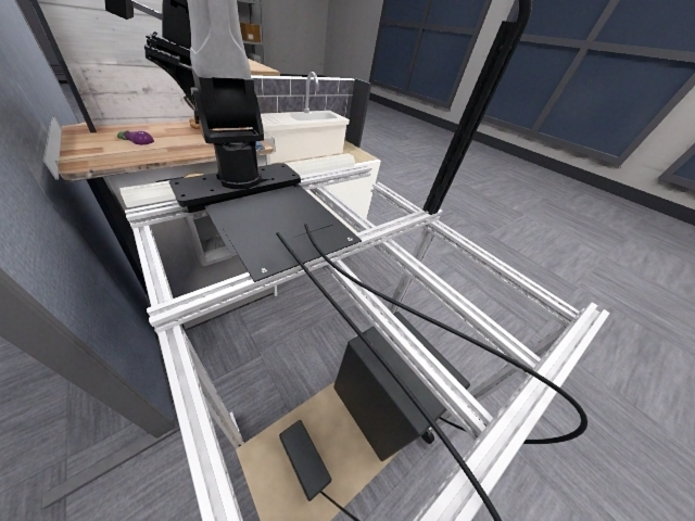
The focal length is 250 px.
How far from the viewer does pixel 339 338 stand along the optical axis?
0.93m

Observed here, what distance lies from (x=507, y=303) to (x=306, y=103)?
3.930ft

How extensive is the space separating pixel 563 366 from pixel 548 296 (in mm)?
141

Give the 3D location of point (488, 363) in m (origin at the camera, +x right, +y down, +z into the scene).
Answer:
(0.503, 0.379, 0.966)

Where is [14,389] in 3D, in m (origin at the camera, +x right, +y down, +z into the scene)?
(-0.939, 0.362, 0.621)

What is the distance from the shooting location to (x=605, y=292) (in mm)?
1396

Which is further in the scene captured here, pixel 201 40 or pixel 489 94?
pixel 489 94

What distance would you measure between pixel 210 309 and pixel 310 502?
545mm

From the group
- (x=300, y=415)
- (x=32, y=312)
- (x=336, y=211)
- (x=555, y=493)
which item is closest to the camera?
(x=32, y=312)

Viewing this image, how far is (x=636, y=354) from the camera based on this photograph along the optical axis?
3.691ft

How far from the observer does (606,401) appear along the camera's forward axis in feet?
3.09

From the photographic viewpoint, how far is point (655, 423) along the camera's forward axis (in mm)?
916

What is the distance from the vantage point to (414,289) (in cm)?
117.7

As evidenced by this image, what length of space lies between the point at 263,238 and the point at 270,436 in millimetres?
542

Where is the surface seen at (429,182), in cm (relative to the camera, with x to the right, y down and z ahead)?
(63.3, -62.3, 208.1)

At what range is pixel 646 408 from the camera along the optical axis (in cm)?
95.1

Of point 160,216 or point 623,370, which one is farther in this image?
point 623,370

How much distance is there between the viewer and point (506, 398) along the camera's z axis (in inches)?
34.61

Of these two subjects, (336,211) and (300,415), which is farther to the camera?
(300,415)

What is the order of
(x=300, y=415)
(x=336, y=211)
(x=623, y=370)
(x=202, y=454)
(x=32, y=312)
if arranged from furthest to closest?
(x=623, y=370) → (x=300, y=415) → (x=336, y=211) → (x=32, y=312) → (x=202, y=454)

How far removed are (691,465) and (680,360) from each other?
19.16 inches

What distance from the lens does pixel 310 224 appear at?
1.208 feet

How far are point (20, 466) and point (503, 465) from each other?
1.01 metres
